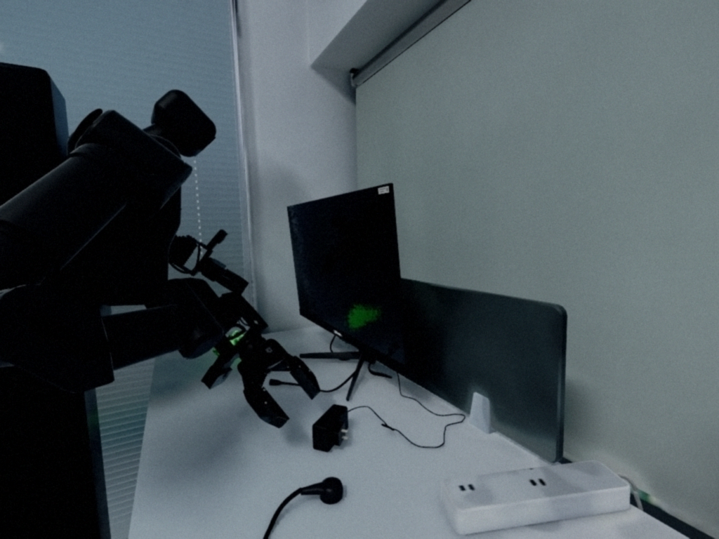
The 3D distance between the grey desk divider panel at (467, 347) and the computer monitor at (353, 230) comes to 34.5 cm.
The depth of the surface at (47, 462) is 65.7 cm.
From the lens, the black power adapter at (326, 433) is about 62.7 cm away.
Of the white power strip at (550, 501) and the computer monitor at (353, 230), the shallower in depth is the white power strip.
